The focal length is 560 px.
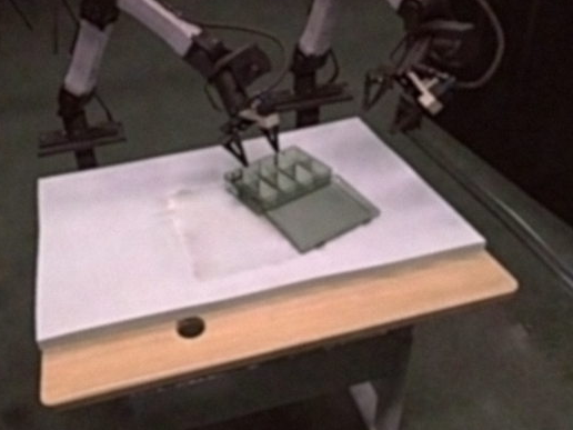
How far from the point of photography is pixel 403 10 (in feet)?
3.597

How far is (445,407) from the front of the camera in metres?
1.547

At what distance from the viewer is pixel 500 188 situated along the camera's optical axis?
2.319m

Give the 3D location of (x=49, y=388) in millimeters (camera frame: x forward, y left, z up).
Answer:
(823, 362, -261)

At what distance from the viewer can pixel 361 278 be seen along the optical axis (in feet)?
3.374

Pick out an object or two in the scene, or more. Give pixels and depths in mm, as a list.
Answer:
- plastic organizer box (331, 207): 1132 mm

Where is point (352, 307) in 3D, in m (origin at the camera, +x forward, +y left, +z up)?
(0.974, -0.101, -0.149)

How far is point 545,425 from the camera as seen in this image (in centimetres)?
152.4

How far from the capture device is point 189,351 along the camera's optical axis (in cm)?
88.8

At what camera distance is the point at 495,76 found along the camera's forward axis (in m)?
2.116

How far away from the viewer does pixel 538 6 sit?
6.108 ft
